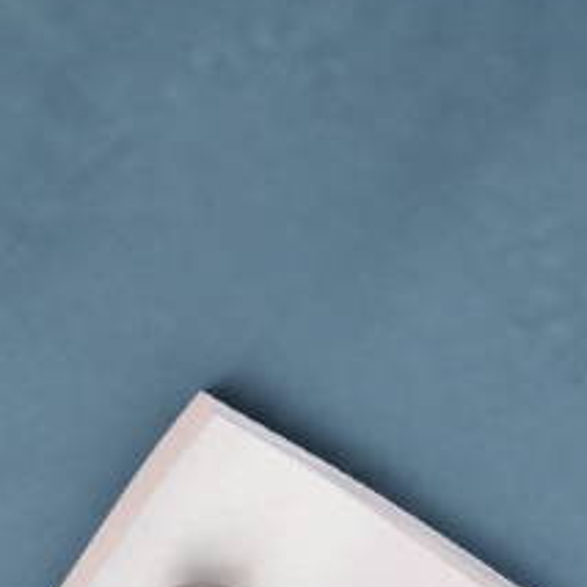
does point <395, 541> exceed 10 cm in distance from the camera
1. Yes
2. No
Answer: 1
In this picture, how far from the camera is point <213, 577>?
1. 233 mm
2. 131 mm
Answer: 1
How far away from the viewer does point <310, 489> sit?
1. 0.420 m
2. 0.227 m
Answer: 2
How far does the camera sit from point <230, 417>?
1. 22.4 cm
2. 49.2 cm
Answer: 1
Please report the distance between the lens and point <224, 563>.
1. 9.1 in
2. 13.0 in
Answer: 1
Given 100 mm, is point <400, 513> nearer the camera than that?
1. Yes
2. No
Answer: 2
